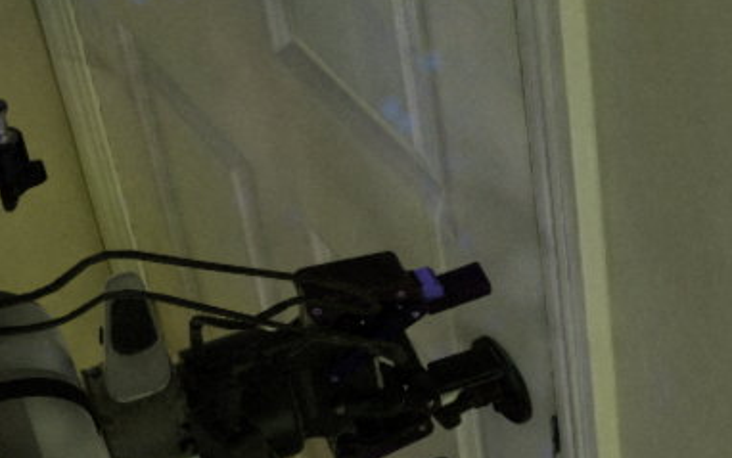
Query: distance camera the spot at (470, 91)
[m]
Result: Around 1.38 metres.
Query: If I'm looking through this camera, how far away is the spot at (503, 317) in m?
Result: Around 1.50 metres.
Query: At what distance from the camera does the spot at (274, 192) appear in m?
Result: Around 1.83 metres.
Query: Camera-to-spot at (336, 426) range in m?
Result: Around 1.28 metres.
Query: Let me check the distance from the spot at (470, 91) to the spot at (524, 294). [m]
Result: Around 0.15 metres.
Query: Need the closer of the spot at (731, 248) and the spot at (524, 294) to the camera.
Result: The spot at (731, 248).
